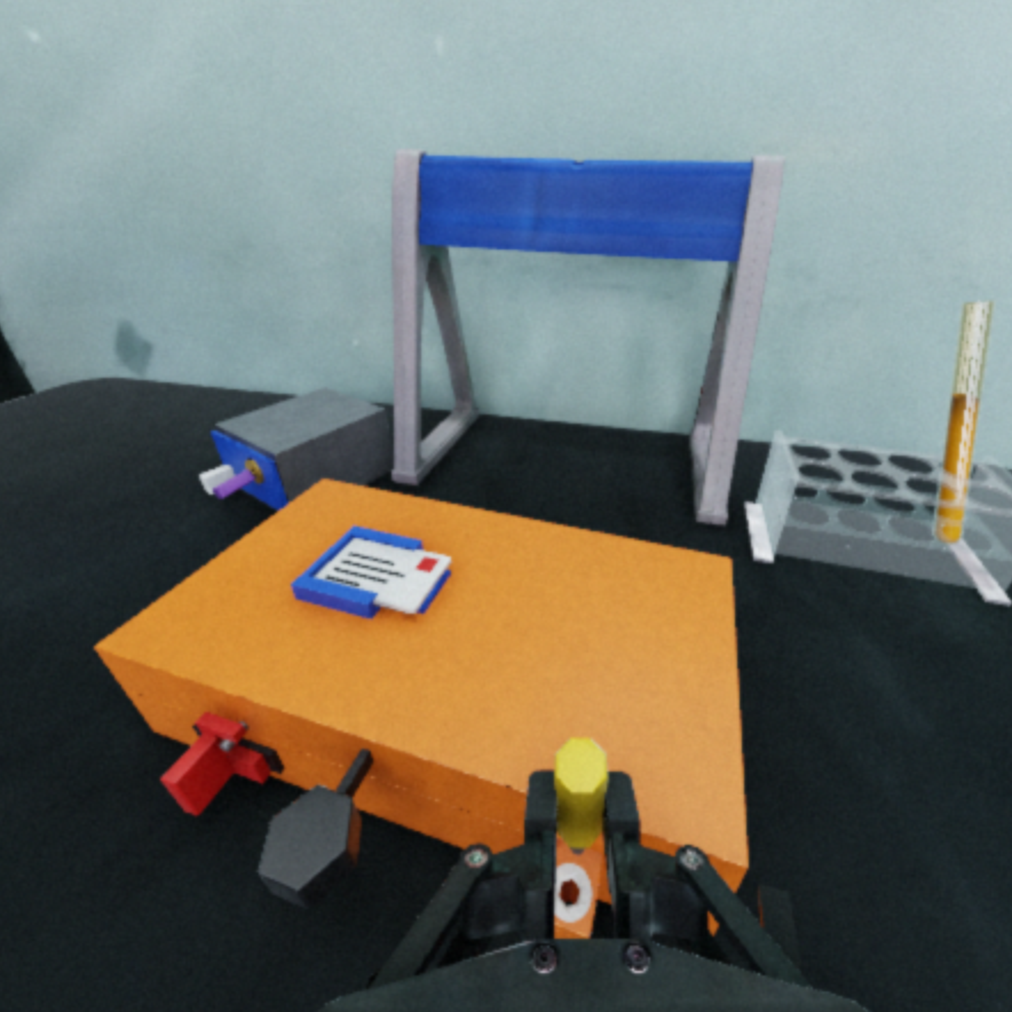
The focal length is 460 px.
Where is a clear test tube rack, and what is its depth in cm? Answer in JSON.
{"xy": [829, 530], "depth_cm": 33.0}
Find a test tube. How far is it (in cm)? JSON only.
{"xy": [965, 374], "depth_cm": 32.6}
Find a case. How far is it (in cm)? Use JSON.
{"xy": [584, 619], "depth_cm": 22.4}
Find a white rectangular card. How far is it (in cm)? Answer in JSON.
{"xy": [399, 582], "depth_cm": 23.2}
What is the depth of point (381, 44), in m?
0.42
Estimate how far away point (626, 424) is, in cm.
57.0
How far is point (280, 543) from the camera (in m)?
0.27
